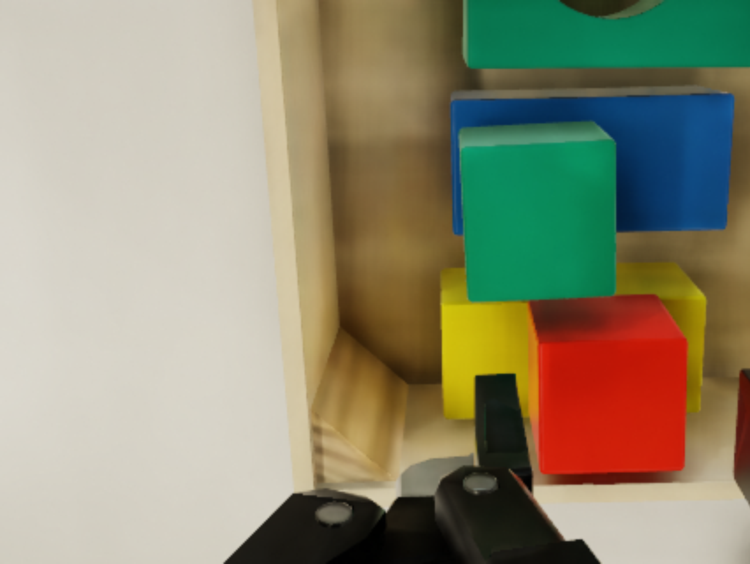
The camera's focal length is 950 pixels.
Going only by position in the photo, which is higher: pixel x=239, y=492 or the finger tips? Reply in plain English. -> The finger tips are higher in the photo.
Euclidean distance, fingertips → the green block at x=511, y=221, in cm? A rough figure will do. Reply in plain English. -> Measured at the fingertips, my distance to the green block at x=511, y=221 is 4 centimetres.
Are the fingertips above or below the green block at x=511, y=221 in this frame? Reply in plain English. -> In the frame, the fingertips are below the green block at x=511, y=221.
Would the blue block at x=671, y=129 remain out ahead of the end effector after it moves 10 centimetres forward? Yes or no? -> No.
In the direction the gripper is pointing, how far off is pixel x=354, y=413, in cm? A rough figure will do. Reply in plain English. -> Along where the gripper points, the separation between its tips and pixel x=354, y=413 is 4 centimetres.
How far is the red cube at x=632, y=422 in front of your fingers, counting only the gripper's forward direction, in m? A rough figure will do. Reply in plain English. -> Measured along the approach axis, the fingertips are short of the red cube at x=632, y=422 by 0.02 metres.
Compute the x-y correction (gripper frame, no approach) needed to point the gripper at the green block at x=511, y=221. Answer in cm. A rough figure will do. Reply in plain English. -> Aligning the claw with the green block at x=511, y=221 in the tool frame takes 2 centimetres left and 3 centimetres up.
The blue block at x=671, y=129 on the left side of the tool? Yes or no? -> No.
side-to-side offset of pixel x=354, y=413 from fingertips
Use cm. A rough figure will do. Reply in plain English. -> Seen from the wrist camera, pixel x=354, y=413 is offset from the fingertips by 5 centimetres left.
